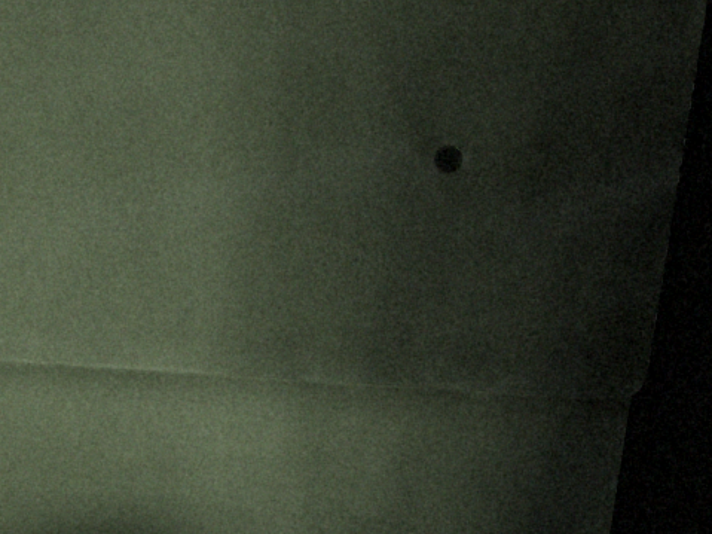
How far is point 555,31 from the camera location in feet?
0.38

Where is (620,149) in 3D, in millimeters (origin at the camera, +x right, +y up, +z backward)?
(25, 11, -120)

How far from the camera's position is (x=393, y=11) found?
0.12 m

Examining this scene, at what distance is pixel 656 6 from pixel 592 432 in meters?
0.05

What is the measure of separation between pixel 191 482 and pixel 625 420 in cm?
5.1

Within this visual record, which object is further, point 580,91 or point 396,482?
point 396,482

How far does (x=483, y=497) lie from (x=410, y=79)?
5.5 centimetres

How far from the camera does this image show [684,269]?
147mm

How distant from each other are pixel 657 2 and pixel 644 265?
0.03 m

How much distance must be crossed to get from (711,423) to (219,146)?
0.237ft

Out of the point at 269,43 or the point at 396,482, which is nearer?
the point at 269,43

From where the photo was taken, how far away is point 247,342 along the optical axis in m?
0.13

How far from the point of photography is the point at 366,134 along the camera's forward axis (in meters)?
0.12

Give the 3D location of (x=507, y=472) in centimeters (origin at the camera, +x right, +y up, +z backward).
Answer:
(1.8, -2.4, -14.8)

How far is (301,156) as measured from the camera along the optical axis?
0.394 ft

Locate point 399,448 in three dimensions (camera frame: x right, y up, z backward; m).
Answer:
(0.005, -0.021, -0.146)

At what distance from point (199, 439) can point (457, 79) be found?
0.179 ft

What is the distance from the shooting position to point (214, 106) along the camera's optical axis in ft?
0.39

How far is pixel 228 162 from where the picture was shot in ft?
0.39

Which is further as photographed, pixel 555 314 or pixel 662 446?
pixel 662 446

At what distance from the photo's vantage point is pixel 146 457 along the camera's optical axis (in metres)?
0.15
